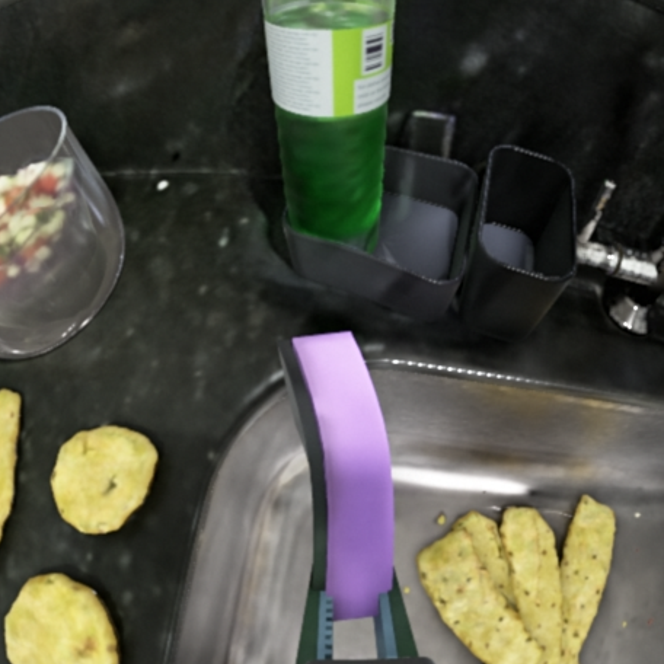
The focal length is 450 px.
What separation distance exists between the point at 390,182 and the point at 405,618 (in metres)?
0.287

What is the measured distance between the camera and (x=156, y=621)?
0.193 meters

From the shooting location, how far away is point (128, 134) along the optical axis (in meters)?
0.328

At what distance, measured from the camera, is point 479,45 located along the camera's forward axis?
226 mm

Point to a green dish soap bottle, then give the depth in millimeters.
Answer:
(325, 91), 184 millimeters

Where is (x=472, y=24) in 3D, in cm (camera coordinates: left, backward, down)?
(-8.0, -21.5, -18.1)

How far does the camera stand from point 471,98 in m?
0.260

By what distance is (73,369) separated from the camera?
272 mm

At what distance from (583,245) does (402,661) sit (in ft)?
0.832

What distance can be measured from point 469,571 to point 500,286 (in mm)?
253

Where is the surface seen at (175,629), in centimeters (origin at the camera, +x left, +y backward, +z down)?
(8.4, -19.3, 15.5)

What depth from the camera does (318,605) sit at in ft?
0.400

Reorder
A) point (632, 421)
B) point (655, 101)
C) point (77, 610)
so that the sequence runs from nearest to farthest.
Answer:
point (77, 610)
point (655, 101)
point (632, 421)

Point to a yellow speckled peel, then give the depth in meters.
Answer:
(457, 578), 0.337 meters

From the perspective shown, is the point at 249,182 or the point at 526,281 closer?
the point at 526,281

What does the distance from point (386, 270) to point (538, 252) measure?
4.87 inches

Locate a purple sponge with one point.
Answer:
(334, 430)

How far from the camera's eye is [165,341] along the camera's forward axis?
0.280 metres

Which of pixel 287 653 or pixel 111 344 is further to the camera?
pixel 287 653

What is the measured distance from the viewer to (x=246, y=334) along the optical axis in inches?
11.02
